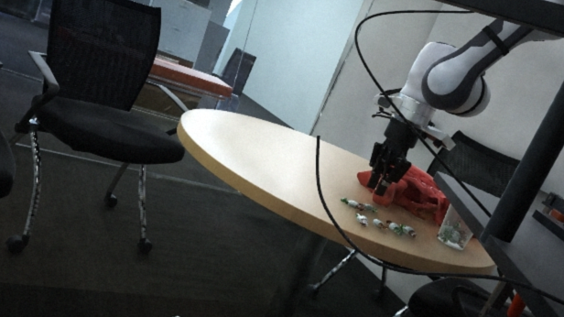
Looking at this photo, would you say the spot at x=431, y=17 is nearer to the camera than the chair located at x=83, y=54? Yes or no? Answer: No.
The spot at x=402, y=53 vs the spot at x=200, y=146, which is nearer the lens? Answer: spot at x=200, y=146
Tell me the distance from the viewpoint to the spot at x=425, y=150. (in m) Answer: 2.62
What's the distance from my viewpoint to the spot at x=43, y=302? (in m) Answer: 1.66
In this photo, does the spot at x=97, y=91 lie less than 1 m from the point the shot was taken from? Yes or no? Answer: No.
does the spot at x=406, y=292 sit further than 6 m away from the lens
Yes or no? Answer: No.
